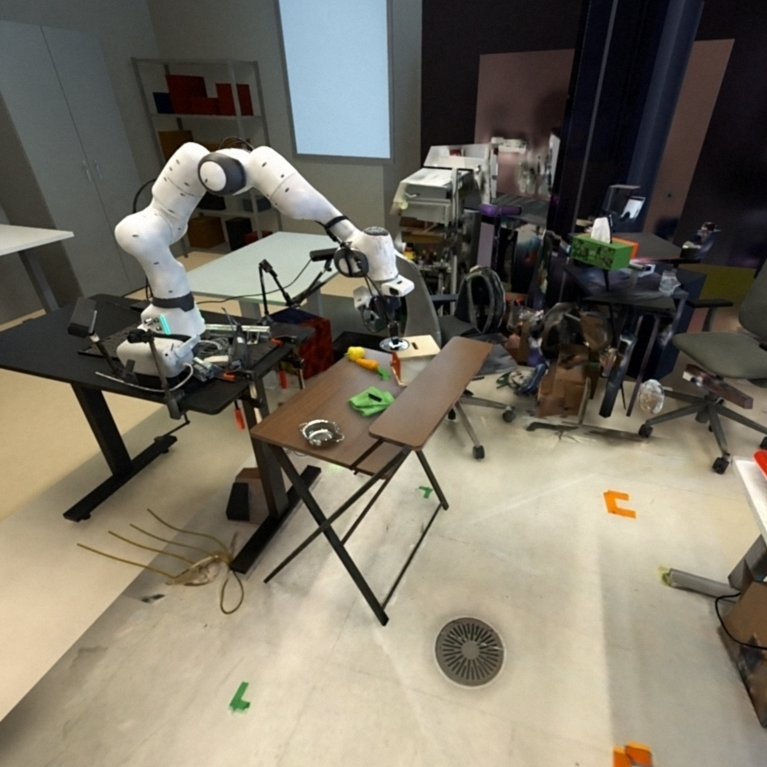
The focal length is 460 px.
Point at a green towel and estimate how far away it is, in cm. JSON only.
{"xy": [381, 402], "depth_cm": 144.6}
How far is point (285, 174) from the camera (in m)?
1.23
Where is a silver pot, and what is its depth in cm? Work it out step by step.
Pixel: (326, 428)
Endpoints: (305, 437), (338, 429)
Size in pixels = √((338 − 305)² + (437 − 429)²) = 34 px
Physical size ≈ 9.4 cm
Depth = focal length × physical size ÷ size in pixels = 460 × 9.4 ÷ 34 = 127.2 cm
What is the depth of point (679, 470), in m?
2.32
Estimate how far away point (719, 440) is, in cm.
233.5
